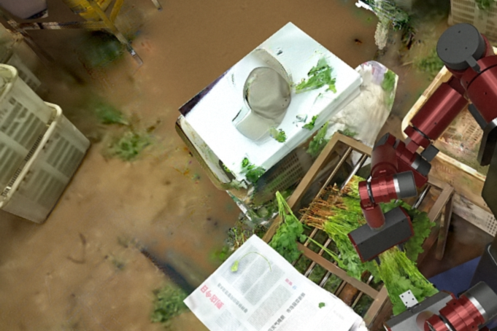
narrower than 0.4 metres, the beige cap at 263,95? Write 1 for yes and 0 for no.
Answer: 1
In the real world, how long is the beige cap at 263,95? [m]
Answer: 0.25 metres
